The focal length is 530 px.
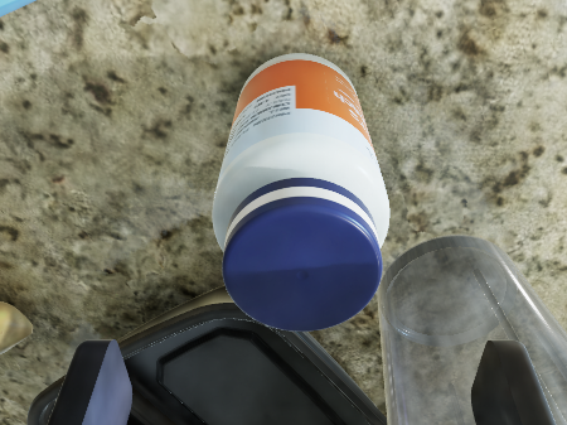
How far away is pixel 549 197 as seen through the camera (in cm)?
23.9

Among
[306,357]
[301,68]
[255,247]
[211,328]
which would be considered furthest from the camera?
[211,328]

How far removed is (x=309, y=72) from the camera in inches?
7.16

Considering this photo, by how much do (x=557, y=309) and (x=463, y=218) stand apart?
82mm

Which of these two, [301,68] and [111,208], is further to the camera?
[111,208]

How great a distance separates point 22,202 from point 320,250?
176mm

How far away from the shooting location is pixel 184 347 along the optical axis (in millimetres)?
290

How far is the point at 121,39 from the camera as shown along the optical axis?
0.20 meters

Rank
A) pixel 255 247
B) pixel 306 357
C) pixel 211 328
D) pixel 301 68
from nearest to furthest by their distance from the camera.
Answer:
pixel 255 247
pixel 301 68
pixel 306 357
pixel 211 328

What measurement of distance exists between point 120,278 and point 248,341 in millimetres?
74

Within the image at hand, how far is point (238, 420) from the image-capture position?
32.0 centimetres

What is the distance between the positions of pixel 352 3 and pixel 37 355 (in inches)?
9.72

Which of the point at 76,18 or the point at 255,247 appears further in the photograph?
the point at 76,18

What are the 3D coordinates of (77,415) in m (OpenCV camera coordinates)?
(-0.035, 0.034, 0.093)

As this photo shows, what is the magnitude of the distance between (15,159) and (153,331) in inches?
3.76

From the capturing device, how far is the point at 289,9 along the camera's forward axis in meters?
0.20

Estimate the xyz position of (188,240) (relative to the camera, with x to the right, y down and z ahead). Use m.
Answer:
(-0.045, 0.013, 0.255)

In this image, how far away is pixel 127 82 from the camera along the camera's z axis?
0.21 metres

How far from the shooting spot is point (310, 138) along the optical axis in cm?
13.6

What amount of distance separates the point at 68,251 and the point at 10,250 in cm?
2.8

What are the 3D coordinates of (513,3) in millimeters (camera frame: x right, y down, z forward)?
(87, -79, 193)

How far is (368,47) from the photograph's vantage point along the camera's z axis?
203 millimetres
